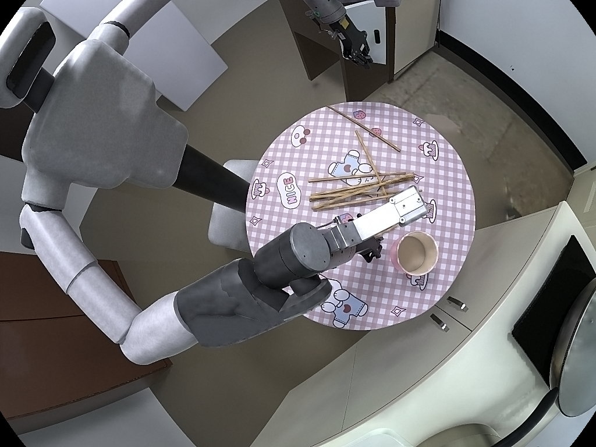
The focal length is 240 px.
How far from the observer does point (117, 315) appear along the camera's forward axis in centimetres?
29.6

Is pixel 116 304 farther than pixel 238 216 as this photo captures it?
No

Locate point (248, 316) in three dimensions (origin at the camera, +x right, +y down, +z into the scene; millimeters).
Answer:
(-55, 105, 256)

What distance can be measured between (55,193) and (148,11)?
42.2cm

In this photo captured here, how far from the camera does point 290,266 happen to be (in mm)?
248

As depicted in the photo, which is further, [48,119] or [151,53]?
[151,53]

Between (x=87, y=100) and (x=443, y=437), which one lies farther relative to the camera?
(x=443, y=437)

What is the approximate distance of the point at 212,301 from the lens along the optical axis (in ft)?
0.852

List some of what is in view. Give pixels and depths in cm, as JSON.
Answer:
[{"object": "wooden chopstick", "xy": [355, 193], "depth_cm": 54.5}, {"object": "pink cup", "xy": [406, 255], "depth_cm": 50.6}]

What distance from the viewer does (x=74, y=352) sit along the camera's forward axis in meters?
0.885

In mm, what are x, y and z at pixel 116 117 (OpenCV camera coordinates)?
(-332, -195, 328)

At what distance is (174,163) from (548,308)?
92.6 centimetres

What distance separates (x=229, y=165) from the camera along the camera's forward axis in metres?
1.270

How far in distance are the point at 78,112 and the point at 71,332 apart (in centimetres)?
157.7

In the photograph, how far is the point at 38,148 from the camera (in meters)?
0.204

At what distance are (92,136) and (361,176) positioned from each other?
0.570 m

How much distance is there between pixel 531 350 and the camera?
0.293 metres

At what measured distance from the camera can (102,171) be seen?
33.0 cm
